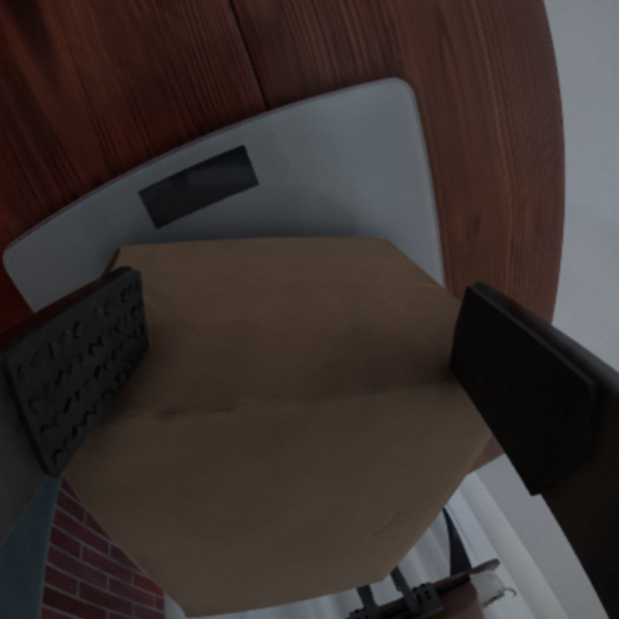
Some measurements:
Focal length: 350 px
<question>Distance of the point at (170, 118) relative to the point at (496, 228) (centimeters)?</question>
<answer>25.3 cm</answer>
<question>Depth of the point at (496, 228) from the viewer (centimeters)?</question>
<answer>25.8 cm</answer>
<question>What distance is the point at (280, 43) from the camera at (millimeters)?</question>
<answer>158 mm</answer>
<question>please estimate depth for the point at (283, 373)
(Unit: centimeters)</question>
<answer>8.7 cm</answer>
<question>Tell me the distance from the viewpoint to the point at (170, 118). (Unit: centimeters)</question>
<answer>16.1 cm</answer>
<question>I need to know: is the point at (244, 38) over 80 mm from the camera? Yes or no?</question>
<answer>Yes</answer>
